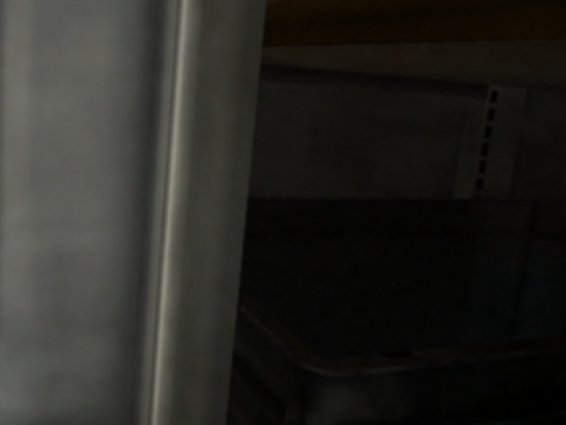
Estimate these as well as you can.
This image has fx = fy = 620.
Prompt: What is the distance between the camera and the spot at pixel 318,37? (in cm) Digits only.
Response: 28.8

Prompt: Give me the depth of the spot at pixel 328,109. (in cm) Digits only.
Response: 83.3

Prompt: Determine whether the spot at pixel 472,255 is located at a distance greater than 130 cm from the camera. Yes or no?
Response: No.

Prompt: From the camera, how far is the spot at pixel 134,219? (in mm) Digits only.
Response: 78

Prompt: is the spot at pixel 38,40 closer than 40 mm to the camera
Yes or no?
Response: No.

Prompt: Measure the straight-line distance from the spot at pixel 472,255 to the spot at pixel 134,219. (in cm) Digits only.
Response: 83.7

